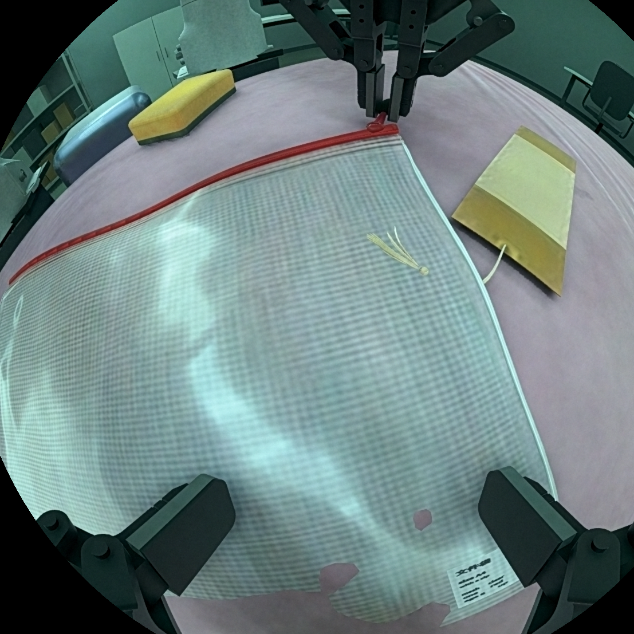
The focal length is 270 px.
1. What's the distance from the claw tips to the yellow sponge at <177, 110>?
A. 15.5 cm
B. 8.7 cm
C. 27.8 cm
C.
